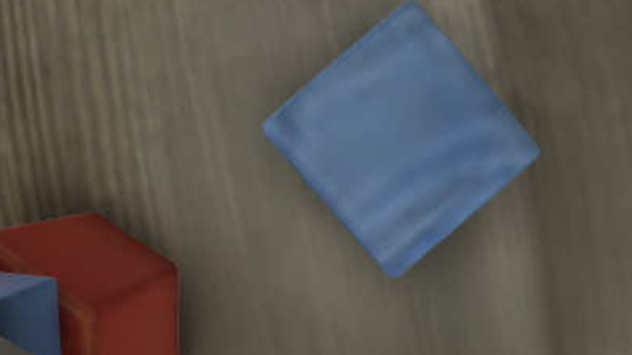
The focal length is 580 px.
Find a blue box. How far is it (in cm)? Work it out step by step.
Location: (414, 108)
Edges: (334, 60), (470, 216)
Apparent size = √((470 − 334)² + (216 − 60)²) = 207 px
Real size ≈ 2.9 cm
Depth = focal length × real size ÷ apparent size = 580 × 2.9 ÷ 207 = 8.1 cm
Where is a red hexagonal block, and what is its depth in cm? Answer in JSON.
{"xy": [110, 344], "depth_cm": 8.0}
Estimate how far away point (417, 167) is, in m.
0.079
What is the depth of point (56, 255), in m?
0.082
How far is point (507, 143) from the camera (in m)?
0.078
